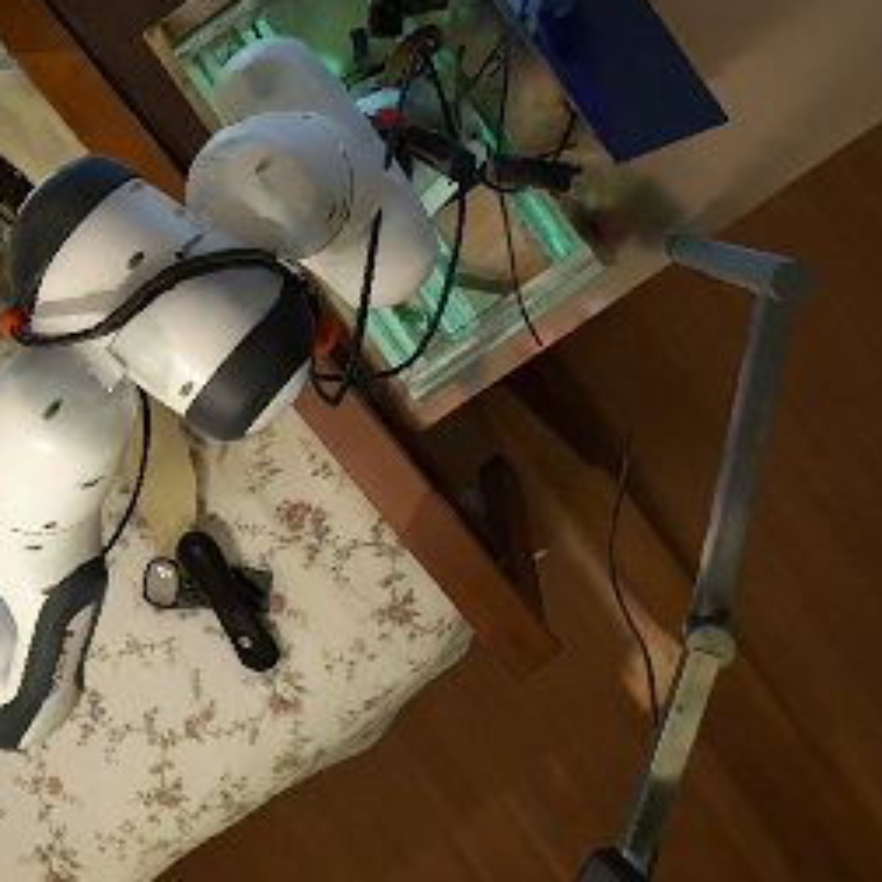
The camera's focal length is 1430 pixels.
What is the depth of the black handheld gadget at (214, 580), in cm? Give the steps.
Actual size ~ 19.1 cm
Opposite edges: (185, 532), (269, 668)
Size in the image = sqrt((269 - 185)**2 + (668 - 532)**2) = 160 px
Depth = focal length * actual size / size in the image = 1430 * 19.1 / 160 = 170.7 cm
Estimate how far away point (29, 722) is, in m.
1.101
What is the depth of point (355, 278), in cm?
117.4
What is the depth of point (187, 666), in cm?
169.9
